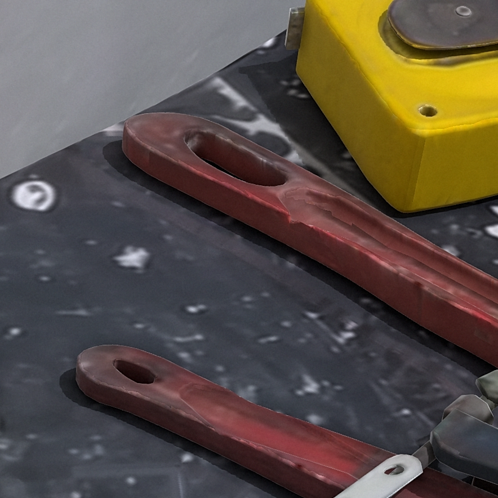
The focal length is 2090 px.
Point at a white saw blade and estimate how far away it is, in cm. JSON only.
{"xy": [370, 486], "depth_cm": 52.7}
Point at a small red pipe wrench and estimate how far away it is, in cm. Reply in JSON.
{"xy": [258, 438], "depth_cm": 55.6}
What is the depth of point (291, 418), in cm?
56.2
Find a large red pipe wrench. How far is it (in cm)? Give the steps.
Location: (378, 250)
Edge pixels: (305, 255), (341, 189)
Span in pixels = √((341 − 305)² + (255 − 189)²) = 75 px
Physical span ≈ 2.3 cm
Distance = focal length × physical span / span in pixels = 2090 × 2.3 / 75 = 64.1 cm
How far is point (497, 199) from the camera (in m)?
0.65
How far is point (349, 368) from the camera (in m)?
0.59
